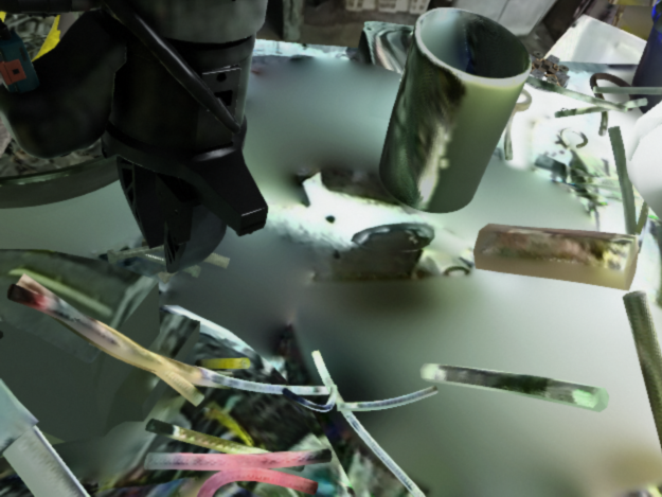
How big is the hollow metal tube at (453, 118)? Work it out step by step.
True size ≈ 15.8 cm
Opposite edges: (429, 212), (481, 15)
Size in the image = √((481 - 429)² + (212 - 15)²) = 204 px
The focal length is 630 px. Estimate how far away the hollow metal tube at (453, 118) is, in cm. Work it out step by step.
Distance from the camera = focal length × true size / size in the image = 630 × 15.8 / 204 = 48.8 cm
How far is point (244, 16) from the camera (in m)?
0.271
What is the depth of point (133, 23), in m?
0.251
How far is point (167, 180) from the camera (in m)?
0.318
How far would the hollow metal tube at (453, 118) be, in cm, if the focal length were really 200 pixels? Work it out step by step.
Distance from the camera = focal length × true size / size in the image = 200 × 15.8 / 204 = 15.5 cm
